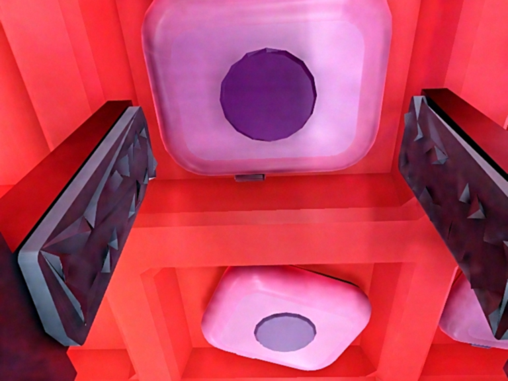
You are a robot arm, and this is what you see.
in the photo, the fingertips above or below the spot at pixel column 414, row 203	Above
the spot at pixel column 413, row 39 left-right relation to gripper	Right
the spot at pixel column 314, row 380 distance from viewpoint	12.7 cm
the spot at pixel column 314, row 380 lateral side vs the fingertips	Right
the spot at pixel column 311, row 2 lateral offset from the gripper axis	Right 0.5 cm
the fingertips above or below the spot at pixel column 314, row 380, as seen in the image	Above
